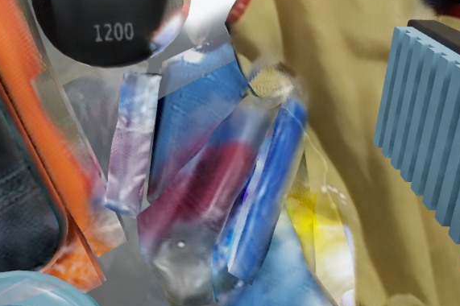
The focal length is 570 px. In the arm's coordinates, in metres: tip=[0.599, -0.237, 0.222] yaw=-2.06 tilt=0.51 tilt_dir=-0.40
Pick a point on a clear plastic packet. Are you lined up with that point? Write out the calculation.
Clear plastic packet: at (234, 143)
Going straight down, the gripper lands at: (170, 129)
Gap right in the picture ≈ 0.026 m
Gap up in the picture ≈ -0.009 m
Picture right, in the arm's axes = (cos(yaw), sin(yaw)) = (cos(-2.06), sin(-2.06)) = (-0.470, -0.883)
Picture up, in the arm's axes = (-sin(yaw), cos(yaw)) = (0.883, -0.470)
Move = gap right × picture right + gap up × picture up = 0.026 × (-0.470, -0.883) + (-0.009) × (0.883, -0.470) = (-0.020, -0.019) m
Goal = tip + move = (0.599, -0.237) + (-0.020, -0.019) = (0.579, -0.256) m
Distance to move = √((-0.020)² + (-0.019)²) = 0.028 m
Lined up (within 0.02 m)? 0.028 ≥ 0.02, so no
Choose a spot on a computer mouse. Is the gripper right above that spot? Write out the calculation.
Computer mouse: at (89, 2)
Going straight down, the gripper lands at: (170, 129)
Gap right in the picture ≈ -0.034 m
Gap up in the picture ≈ 0.051 m
Picture right, in the arm's axes = (cos(yaw), sin(yaw)) = (cos(-2.06), sin(-2.06)) = (-0.470, -0.883)
Picture up, in the arm's axes = (-sin(yaw), cos(yaw)) = (0.883, -0.470)
Move = gap right × picture right + gap up × picture up = -0.034 × (-0.470, -0.883) + 0.051 × (0.883, -0.470) = (0.061, 0.006) m
Goal = tip + move = (0.599, -0.237) + (0.061, 0.006) = (0.660, -0.231) m
Distance to move = √(0.061² + 0.006²) = 0.061 m
Lined up (within 0.02 m)? 0.061 ≥ 0.02, so no
